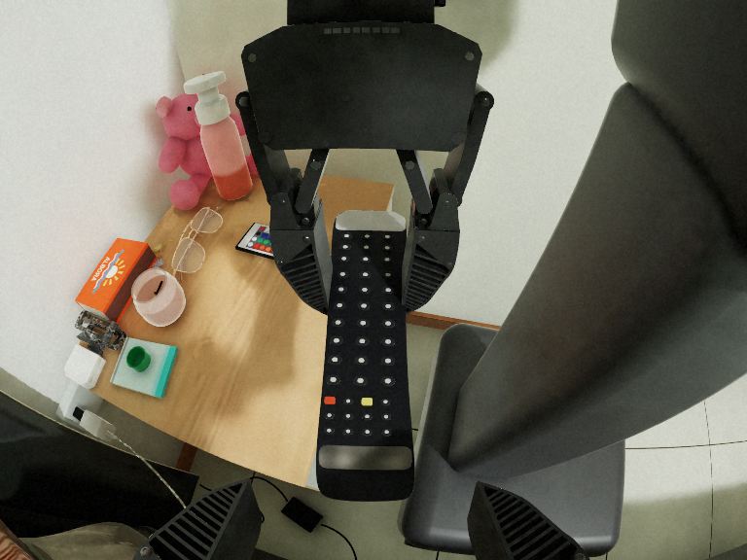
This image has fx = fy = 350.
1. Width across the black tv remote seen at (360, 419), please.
I'd say 4.3 centimetres.
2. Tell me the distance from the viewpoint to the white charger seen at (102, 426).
Looks like 36.0 centimetres.
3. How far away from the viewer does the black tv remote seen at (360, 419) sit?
I'd estimate 15.5 centimetres.
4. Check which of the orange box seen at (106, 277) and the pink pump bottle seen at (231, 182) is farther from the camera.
Farther: the pink pump bottle
